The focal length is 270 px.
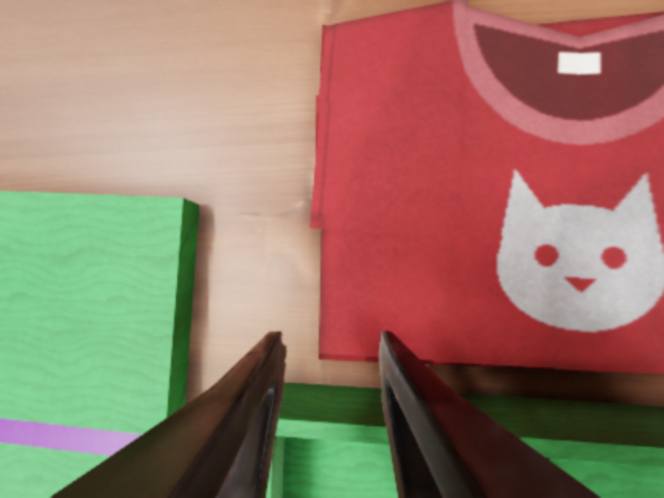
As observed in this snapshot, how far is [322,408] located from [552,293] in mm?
143

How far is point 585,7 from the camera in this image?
0.179m

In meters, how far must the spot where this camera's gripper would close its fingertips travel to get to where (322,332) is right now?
0.068

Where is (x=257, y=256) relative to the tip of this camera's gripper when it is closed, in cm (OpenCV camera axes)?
(-4.9, -3.0, 7.7)

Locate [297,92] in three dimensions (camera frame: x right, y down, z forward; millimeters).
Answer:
(-24, -104, 175)

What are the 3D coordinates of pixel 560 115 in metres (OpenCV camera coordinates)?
(0.130, -0.077, 0.166)

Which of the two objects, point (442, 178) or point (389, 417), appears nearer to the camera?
point (389, 417)

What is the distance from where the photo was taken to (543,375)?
0.168 meters

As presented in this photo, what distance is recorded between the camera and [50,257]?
148mm

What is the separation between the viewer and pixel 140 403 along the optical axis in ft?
0.475

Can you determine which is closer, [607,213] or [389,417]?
[389,417]

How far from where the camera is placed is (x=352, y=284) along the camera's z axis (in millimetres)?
159

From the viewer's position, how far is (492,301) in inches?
6.32

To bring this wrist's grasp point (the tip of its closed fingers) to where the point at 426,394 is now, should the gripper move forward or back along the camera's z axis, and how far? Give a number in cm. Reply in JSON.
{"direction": "back", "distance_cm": 3.7}

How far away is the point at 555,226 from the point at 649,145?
0.220 feet

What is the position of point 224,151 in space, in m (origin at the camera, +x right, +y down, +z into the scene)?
(-0.073, -0.065, 0.172)

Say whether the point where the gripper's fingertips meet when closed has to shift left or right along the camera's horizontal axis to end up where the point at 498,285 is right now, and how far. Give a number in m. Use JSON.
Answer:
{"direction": "right", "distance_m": 0.094}

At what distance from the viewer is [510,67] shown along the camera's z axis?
16.6 cm

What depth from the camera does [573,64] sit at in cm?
16.8

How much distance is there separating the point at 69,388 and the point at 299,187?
0.602ft

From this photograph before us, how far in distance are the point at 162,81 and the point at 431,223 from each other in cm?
20.2

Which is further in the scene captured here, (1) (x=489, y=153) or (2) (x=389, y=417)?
(1) (x=489, y=153)

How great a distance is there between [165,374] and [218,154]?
13.9 centimetres

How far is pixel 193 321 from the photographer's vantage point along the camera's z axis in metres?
0.167

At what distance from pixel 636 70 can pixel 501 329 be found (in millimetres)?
165
